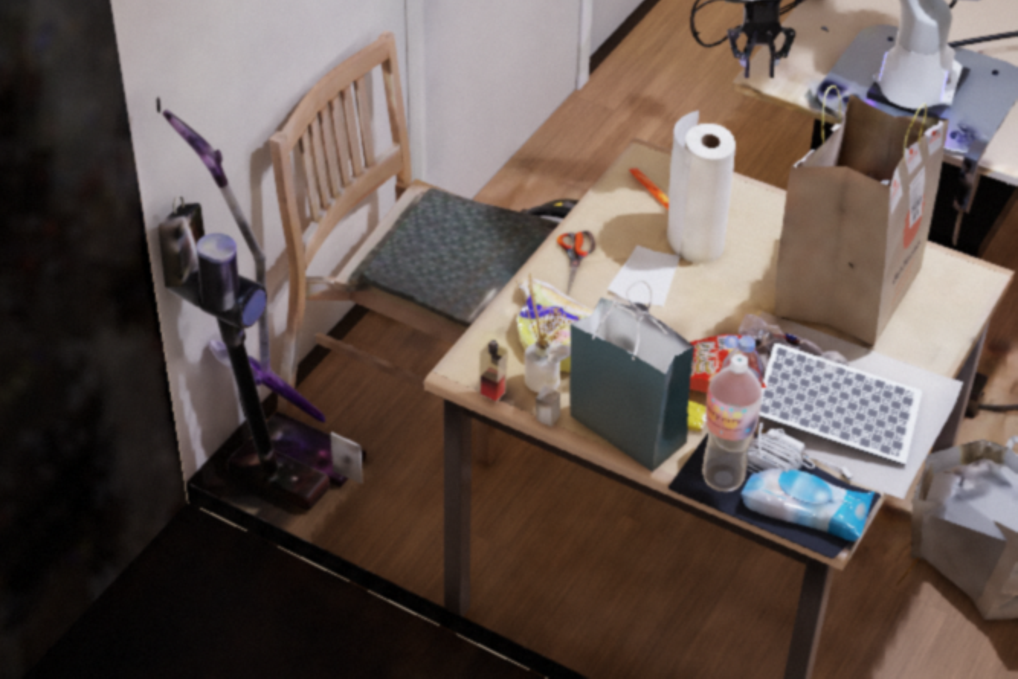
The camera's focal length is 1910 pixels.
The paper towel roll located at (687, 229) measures 0.13 m across.
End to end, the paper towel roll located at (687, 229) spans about 0.30 m.
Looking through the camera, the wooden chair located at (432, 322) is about 4.44 m away.
